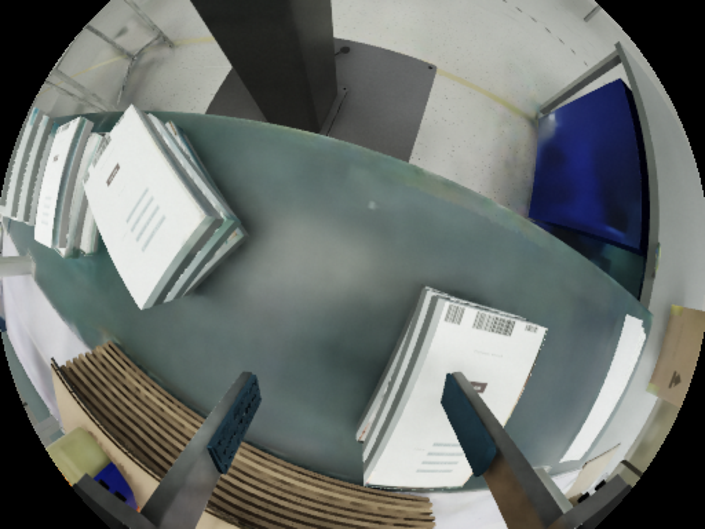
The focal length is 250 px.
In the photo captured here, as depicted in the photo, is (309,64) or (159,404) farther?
(309,64)

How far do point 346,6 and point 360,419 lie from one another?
156.6 centimetres

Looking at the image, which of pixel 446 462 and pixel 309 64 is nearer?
pixel 446 462

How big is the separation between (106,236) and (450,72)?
4.003ft

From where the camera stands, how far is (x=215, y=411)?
7.8cm

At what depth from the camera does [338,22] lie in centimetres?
76.9

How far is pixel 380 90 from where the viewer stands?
20.21 inches

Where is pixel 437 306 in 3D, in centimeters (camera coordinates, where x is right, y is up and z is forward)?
(5.0, -2.5, 13.7)

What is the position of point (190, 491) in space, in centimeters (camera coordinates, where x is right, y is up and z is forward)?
(-5.1, -7.1, 4.2)

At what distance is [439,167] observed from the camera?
2.647 ft

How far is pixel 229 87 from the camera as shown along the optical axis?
1.659 ft

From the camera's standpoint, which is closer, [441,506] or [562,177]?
[441,506]

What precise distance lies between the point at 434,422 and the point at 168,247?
0.202 metres

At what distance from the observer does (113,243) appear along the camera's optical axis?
124mm

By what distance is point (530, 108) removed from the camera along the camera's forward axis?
79.5cm

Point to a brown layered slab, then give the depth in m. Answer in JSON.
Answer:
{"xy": [397, 496], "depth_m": 0.202}

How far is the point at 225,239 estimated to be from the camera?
6.67 inches

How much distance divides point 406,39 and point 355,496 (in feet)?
4.716
